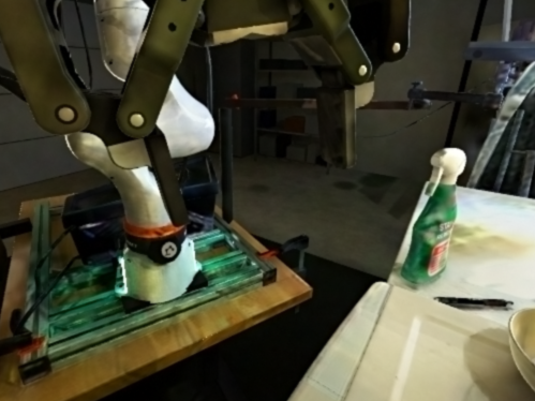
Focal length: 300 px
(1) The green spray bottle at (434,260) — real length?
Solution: 20.0 centimeters
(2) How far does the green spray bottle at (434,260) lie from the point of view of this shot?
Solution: 58.2 centimeters
